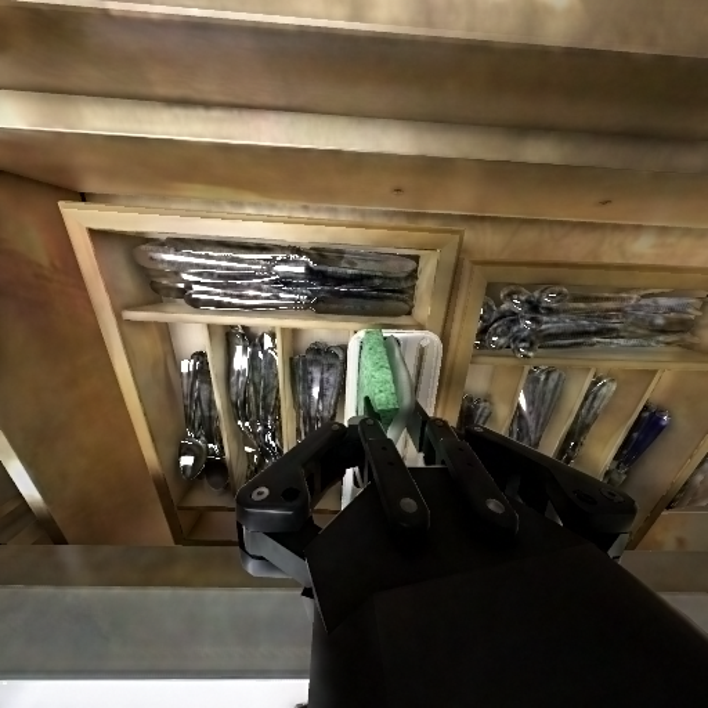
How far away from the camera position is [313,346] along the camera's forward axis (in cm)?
24.7

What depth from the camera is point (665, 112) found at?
98 mm

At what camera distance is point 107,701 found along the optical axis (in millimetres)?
121

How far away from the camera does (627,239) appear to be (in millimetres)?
240

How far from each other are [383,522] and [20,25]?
19.7 cm

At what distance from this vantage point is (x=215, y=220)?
0.167m

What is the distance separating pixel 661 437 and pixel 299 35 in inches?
18.67

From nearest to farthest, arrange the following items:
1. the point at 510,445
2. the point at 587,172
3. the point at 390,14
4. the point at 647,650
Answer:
1. the point at 647,650
2. the point at 390,14
3. the point at 510,445
4. the point at 587,172

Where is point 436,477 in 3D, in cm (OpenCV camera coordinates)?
(3.1, 4.7, 8.7)

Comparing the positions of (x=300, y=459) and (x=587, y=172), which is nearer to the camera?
(x=300, y=459)

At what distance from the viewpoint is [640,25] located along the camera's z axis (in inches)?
2.82

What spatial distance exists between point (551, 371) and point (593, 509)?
222 millimetres

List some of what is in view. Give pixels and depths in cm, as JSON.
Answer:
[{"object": "table knife", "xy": [292, 266], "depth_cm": 20.6}, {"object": "metal utensil", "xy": [551, 332], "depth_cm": 20.5}, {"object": "spoon", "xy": [190, 455], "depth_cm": 27.4}, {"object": "wooden cutlery tray", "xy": [145, 354], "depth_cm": 22.3}]

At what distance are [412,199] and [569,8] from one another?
0.395ft

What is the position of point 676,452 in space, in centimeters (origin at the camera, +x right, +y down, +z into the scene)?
(36.4, 11.1, 25.8)

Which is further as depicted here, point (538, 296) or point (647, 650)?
point (538, 296)

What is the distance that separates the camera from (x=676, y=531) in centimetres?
33.1

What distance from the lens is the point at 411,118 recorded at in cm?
11.0
